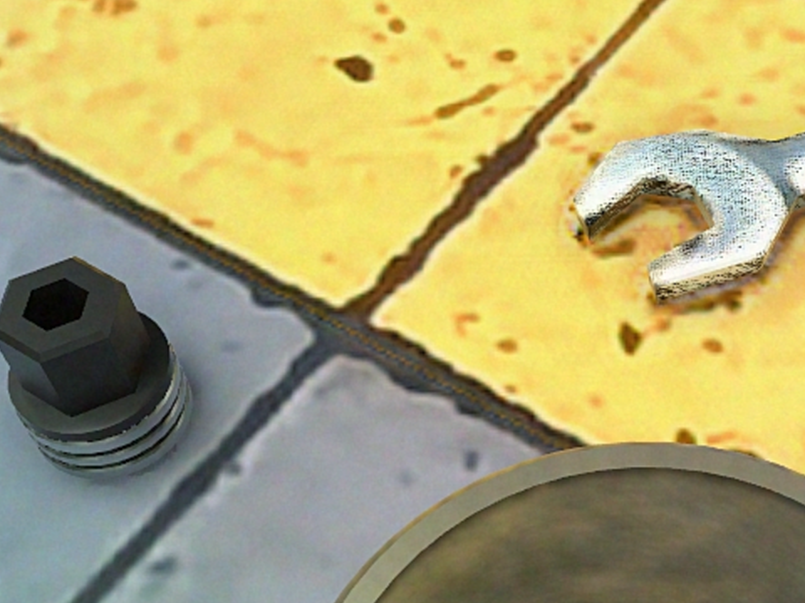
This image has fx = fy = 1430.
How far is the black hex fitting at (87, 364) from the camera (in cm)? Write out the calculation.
Physical span ≈ 4.4 cm
Edges: (44, 266), (135, 472)
Span in the image = √((135 − 44)² + (472 − 266)²) = 225 px
Distance from the camera = focal length × physical span / span in the image = 1430 × 4.4 / 225 = 28.0 cm
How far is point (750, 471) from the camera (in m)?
0.15
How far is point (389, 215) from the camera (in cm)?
33.1
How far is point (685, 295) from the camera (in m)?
0.32
